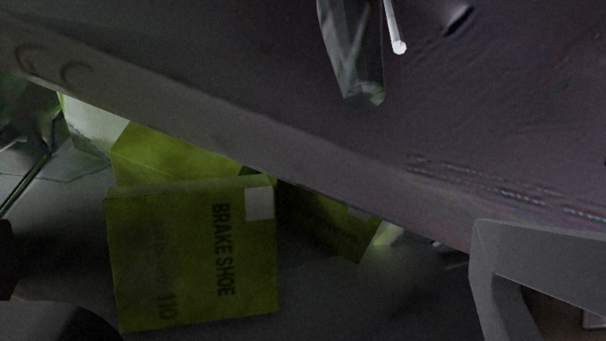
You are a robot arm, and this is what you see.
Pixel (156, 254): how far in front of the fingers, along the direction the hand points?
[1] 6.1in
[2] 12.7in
2
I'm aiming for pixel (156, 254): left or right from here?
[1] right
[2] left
2
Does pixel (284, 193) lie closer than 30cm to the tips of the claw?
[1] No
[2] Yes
1
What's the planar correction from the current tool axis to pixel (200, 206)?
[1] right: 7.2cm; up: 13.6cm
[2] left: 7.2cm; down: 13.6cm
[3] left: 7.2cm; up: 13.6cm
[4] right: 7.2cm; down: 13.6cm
2
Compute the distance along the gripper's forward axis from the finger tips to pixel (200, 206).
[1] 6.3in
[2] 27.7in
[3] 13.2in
3
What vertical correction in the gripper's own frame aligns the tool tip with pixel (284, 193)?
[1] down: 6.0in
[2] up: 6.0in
1
